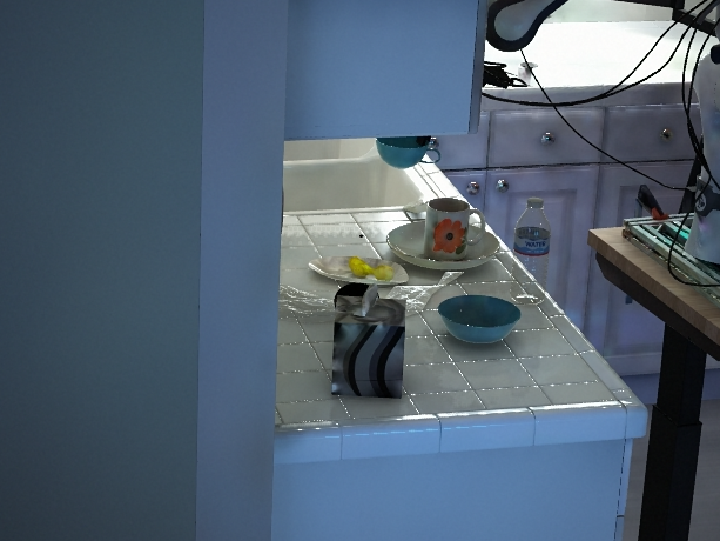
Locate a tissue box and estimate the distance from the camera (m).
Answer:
[361,348], 3.105 m

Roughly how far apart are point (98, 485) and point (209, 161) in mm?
529

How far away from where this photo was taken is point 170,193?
9.062ft

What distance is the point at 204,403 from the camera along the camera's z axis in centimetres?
289.9

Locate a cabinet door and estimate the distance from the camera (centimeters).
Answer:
[482, 11], 282.7 centimeters

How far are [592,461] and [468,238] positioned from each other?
0.744 metres

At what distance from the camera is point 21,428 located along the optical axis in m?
2.841

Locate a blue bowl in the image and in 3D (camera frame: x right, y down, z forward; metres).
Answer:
(465, 309), at (0.187, 0.070, 3.431)

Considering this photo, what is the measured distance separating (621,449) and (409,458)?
14.28 inches

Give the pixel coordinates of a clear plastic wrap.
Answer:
(417, 294)

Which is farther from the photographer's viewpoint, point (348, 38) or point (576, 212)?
point (576, 212)

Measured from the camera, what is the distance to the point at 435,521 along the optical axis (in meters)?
3.142

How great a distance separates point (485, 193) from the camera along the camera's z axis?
193.29 inches

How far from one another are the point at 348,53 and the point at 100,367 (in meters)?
0.582

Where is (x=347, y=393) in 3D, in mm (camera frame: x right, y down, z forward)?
(-21, 198, 3135)

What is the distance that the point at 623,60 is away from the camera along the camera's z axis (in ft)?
16.761

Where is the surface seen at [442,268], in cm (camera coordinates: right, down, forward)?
(15.4, -0.3, 363.9)

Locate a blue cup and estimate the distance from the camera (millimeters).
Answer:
(409,153), 3645 millimeters

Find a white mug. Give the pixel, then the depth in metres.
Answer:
(451,214), 3.654 metres

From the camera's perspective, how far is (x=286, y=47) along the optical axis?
8.921ft

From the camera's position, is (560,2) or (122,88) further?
(560,2)

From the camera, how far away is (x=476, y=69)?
9.383ft
